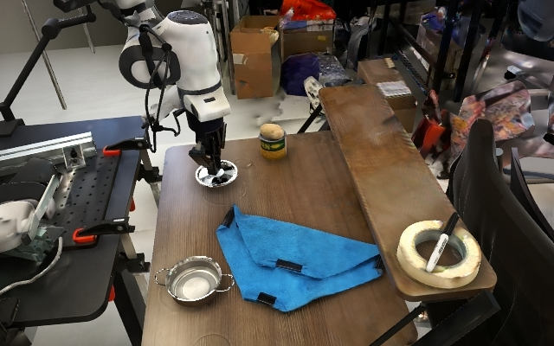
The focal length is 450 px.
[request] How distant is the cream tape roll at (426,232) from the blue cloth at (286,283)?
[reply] About 26.5 centimetres
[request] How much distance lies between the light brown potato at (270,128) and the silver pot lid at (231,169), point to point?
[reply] About 13.4 centimetres
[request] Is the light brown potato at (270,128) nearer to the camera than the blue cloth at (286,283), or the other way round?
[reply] The blue cloth
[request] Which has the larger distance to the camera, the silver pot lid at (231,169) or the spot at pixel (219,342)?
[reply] The silver pot lid at (231,169)
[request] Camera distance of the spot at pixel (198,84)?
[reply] About 85.9 centimetres
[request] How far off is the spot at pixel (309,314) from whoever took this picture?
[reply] About 76.7 centimetres
